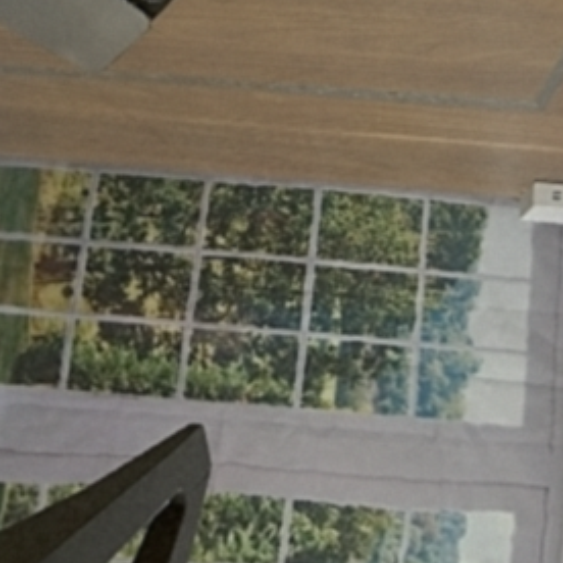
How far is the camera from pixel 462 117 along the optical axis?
2.078 feet

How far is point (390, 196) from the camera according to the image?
879 mm

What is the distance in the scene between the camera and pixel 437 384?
82.9 cm

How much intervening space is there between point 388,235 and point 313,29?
418 mm

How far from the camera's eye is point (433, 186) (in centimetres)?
84.2

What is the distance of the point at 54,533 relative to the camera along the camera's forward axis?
73 millimetres

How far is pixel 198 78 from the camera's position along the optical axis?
0.663m

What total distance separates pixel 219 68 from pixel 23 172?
537mm

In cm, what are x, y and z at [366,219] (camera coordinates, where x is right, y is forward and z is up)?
(17.1, 88.1, 10.9)

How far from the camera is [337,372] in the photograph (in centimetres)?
85.2

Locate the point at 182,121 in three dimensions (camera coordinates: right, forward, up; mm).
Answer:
(-126, 775, 232)

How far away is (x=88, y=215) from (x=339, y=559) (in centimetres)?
74.8

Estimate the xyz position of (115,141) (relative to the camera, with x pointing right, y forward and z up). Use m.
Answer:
(-0.248, 0.879, 0.223)

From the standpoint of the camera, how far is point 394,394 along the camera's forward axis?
83.4 cm

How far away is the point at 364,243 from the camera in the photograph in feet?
2.878

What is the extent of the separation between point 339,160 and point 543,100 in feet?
1.071
